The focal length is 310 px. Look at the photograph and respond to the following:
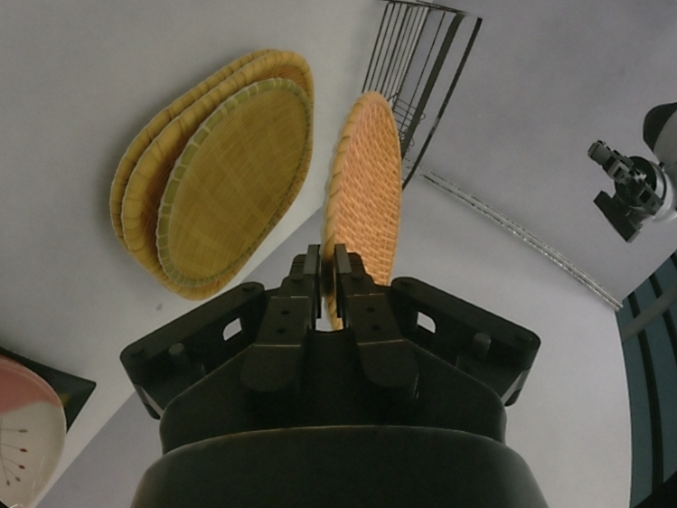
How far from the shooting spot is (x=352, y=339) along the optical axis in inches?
3.41

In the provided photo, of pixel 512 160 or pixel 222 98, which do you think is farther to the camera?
pixel 512 160

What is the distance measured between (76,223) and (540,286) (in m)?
0.868

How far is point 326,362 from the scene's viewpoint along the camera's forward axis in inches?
3.06

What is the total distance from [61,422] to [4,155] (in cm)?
18.7

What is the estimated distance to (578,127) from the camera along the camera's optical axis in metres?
0.562

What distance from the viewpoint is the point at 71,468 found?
20.7cm

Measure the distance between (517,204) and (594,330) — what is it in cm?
41.6

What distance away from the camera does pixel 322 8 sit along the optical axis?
24.1cm

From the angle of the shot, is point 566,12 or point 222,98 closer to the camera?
point 222,98

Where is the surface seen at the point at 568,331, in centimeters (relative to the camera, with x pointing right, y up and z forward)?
(55.5, -18.8, 60.1)

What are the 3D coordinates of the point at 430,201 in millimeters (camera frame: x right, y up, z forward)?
(238, 136, 781)

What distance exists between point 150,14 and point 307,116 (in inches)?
6.23

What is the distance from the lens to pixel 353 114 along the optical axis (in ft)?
0.488

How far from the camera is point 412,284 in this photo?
11.3 cm

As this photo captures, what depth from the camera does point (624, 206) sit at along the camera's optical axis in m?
0.337

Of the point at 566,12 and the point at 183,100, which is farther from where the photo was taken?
the point at 566,12

